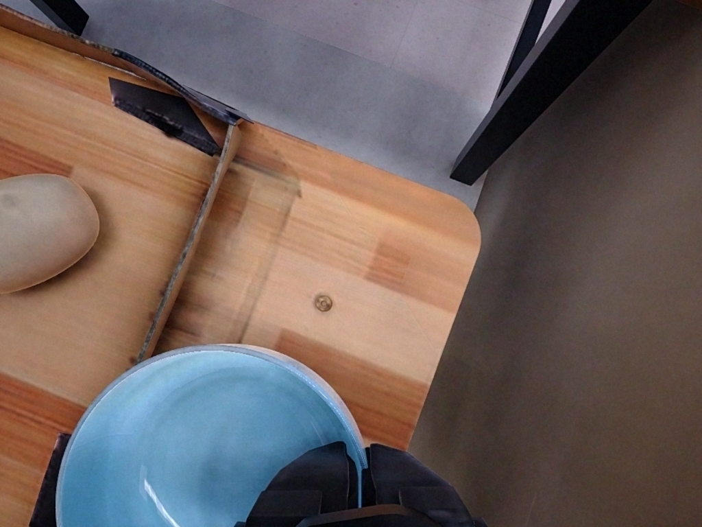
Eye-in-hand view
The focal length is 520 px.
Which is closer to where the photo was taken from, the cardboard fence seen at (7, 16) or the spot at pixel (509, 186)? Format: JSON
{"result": "cardboard fence seen at (7, 16)"}
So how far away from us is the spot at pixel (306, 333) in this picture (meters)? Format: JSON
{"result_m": 0.210}
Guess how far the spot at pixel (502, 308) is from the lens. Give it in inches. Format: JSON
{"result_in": 17.0}
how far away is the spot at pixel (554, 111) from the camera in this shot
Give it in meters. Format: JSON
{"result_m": 0.493}
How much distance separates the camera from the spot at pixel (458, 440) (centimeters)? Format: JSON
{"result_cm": 42.5}
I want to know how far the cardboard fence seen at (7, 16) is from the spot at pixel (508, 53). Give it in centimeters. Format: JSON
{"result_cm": 70.8}
